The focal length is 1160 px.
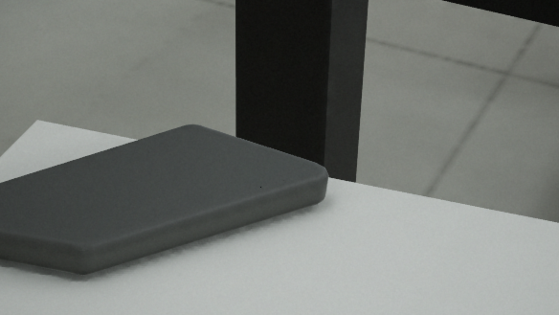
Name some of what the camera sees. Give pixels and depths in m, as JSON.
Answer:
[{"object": "dark grey slab", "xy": [118, 227], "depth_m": 0.248}]

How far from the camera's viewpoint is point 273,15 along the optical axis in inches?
21.57

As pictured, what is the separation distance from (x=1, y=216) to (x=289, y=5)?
30.9 cm

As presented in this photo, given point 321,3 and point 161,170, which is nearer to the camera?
point 161,170

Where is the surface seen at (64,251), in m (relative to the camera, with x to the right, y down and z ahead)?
(-0.045, 0.020, 0.243)

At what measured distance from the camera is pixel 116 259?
0.814 feet

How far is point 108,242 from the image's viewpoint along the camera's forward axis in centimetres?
24.5

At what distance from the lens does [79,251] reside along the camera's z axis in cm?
24.3

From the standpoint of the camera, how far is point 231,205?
25.6 cm

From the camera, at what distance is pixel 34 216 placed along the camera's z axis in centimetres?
25.0

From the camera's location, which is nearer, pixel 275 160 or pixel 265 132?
pixel 275 160

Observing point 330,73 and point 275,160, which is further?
point 330,73

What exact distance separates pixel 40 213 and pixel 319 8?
30.2 centimetres

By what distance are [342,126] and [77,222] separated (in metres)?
0.353

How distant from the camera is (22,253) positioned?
0.247 metres

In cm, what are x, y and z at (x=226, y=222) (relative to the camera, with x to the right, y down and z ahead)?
(-1.2, 1.4, 25.8)

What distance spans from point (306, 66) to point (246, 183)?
297 millimetres

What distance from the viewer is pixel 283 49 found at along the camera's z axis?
1.821 feet
